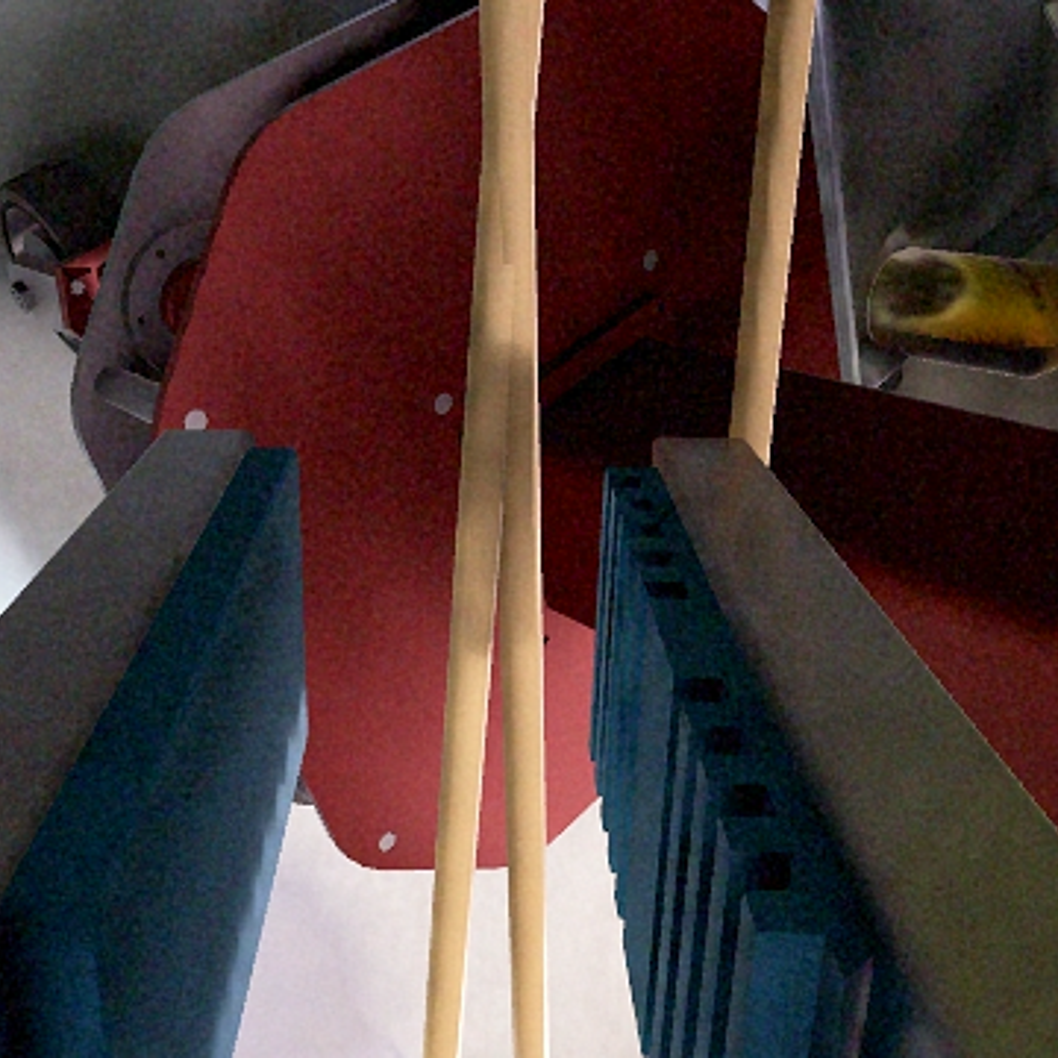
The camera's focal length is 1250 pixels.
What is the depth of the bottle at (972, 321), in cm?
99.3
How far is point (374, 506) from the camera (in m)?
0.696
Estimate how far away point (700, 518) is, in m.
0.065
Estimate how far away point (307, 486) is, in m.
0.663
